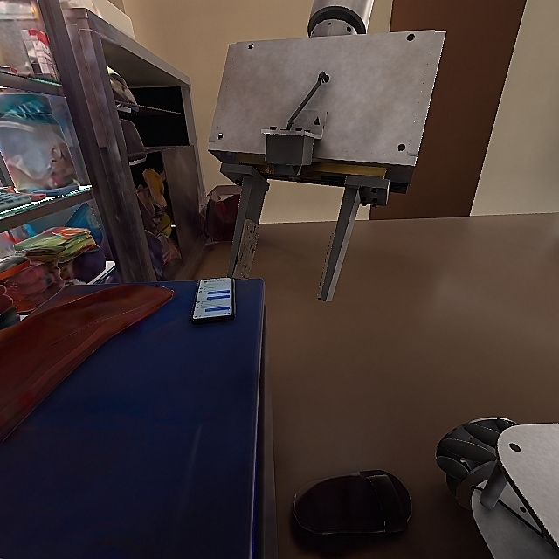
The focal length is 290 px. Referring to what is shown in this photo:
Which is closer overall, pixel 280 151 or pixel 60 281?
pixel 280 151

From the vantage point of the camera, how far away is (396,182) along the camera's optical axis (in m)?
0.205

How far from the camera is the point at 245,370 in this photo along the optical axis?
421mm

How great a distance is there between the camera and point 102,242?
991 millimetres

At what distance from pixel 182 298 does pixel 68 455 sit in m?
0.333

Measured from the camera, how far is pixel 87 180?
90.1 cm

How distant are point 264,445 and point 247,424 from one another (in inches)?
2.85

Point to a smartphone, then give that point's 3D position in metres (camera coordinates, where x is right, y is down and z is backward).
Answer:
(210, 293), at (-0.143, 0.030, -0.603)

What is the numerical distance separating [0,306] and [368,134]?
29.30 inches

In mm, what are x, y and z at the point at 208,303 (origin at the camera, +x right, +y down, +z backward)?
(-138, 47, -569)

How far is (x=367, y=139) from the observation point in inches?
7.27

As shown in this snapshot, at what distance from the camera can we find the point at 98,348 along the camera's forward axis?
1.562 feet

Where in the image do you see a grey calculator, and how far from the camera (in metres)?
[20,201], 0.648 metres

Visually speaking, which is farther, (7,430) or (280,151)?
(7,430)

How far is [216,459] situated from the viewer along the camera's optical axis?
30.7cm

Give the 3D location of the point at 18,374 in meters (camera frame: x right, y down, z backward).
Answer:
(-0.345, 0.125, -0.388)

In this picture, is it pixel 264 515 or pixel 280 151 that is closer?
pixel 280 151

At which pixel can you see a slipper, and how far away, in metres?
(339, 511), 0.585 metres

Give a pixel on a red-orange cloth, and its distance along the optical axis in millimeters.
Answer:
[63, 342], 444 millimeters

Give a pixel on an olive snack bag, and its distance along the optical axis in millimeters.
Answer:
(41, 251), 696 millimeters

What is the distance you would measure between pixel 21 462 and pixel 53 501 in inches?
2.82

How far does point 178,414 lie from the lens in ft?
1.176
